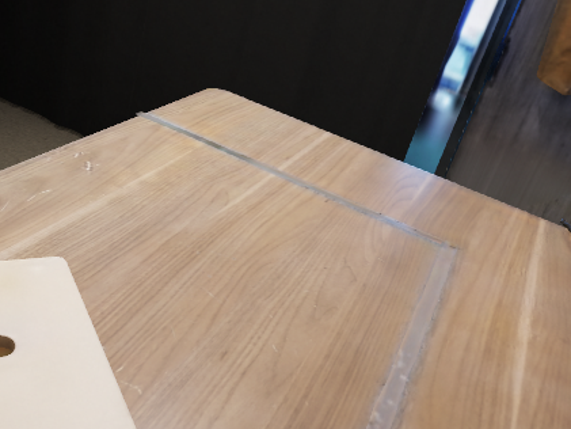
### Can you tell me whether the point at 214,258 or the point at 362,68 is closer to the camera?
the point at 214,258

### How far does the camera sit from the point at 483,97?
212.0 cm

### Estimate the camera's range to the point at 379,173.
96.7 cm

